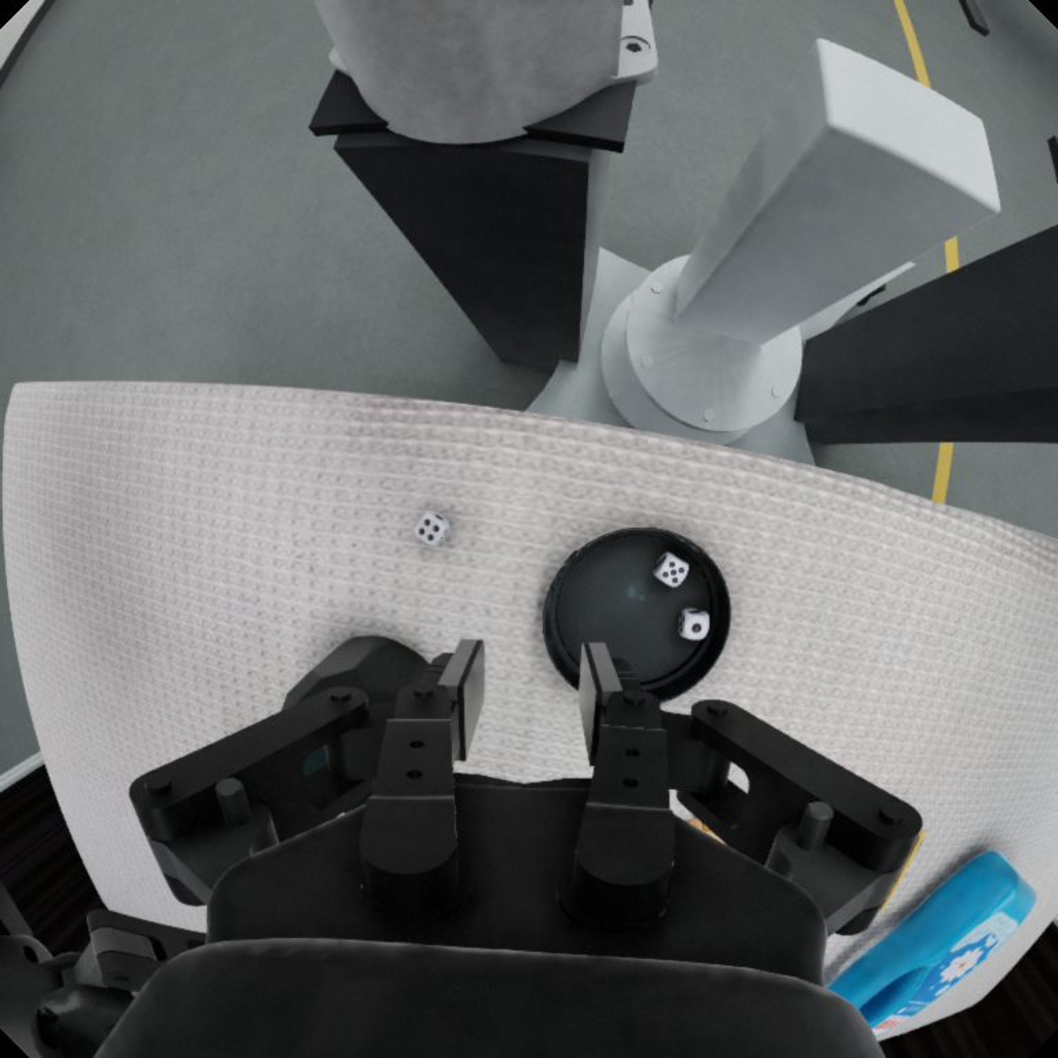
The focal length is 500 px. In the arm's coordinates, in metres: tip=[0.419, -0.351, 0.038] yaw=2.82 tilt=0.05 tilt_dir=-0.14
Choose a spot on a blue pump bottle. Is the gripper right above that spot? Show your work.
Blue pump bottle: at (915, 933)
Where the gripper would land: (543, 617)
Error right in the picture ≈ 0.296 m
Error up in the picture ≈ -0.263 m
Picture right, in the arm's axes = (cos(yaw), sin(yaw)) = (cos(2.82), sin(2.82)) = (-0.949, 0.316)
Picture up, in the arm's axes = (-sin(yaw), cos(yaw)) = (-0.316, -0.949)
Move = error right · picture right + error up · picture up = 0.296 · (-0.949, 0.316) + (-0.263) · (-0.316, -0.949) = (-0.198, 0.343) m
New position = tip + move = (0.419, -0.351) + (-0.198, 0.343) = (0.221, -0.008) m
Length of the move = √((-0.198)² + 0.343²) = 0.396 m
Lined up (within 0.02 m)? 0.396 ≥ 0.02, so no
